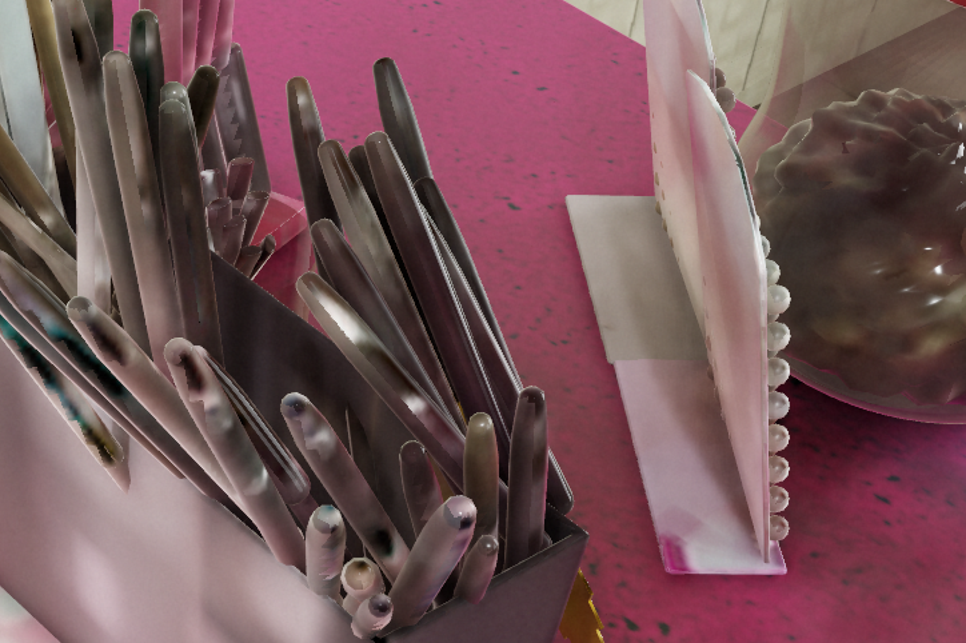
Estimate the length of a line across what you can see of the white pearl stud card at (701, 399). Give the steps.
Real size ≈ 14.1 cm
Endpoints: (701, 79), (701, 574)
Size in the image = 574 − 79 = 495 px
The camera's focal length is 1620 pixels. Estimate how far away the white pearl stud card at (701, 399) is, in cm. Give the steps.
Depth = focal length × real size / size in the image = 1620 × 14.1 / 495 = 46.1 cm
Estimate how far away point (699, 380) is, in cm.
53.2
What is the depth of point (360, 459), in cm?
38.6
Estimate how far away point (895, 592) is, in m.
0.47
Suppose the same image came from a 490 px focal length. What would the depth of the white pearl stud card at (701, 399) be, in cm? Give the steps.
Depth = focal length × real size / size in the image = 490 × 14.1 / 495 = 14.0 cm
